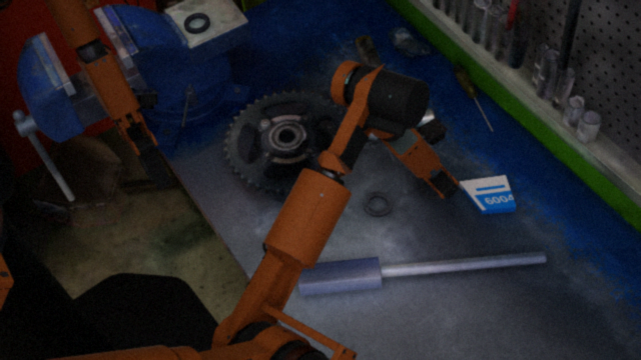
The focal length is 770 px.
The black sprocket at x=283, y=164 lies at a distance from the socket at x=588, y=121 of about 42.2 centimetres.
Between the spot at x=497, y=177 and the socket at x=588, y=121, the one lying at greater depth is the spot at x=497, y=177.
The camera is separated from the black sprocket at x=283, y=164 by 111.3 centimetres.
Comparing the spot at x=288, y=32 with the spot at x=294, y=146, the object at greater depth is the spot at x=288, y=32.
As the crow flies, the spot at x=121, y=176 to the spot at x=497, y=177 is 129.2 centimetres.
The segment joining the spot at x=295, y=146 and the spot at x=141, y=256 has a length of 106.7 centimetres.
